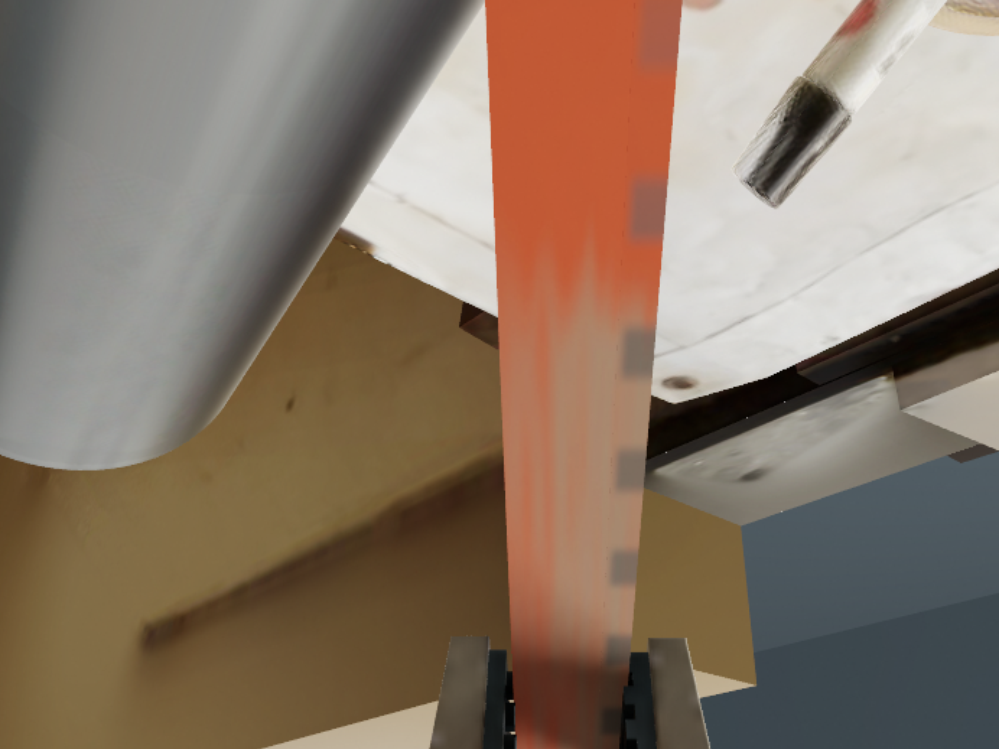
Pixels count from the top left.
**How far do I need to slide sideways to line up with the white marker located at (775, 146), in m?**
0.047 m to the right.

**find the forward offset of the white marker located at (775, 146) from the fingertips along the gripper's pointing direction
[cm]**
About 14.3 cm.

